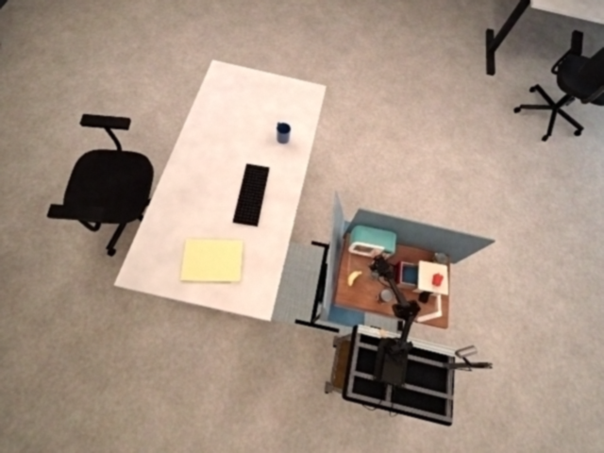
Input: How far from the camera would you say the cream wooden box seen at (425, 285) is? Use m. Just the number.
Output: 1.65
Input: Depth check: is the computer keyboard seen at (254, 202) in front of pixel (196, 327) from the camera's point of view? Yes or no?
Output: yes
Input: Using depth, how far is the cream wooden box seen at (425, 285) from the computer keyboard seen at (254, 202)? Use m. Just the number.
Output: 0.96
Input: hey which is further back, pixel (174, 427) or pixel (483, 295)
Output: pixel (483, 295)
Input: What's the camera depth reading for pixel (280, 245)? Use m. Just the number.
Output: 1.71
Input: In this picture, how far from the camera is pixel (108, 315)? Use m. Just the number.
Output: 2.18
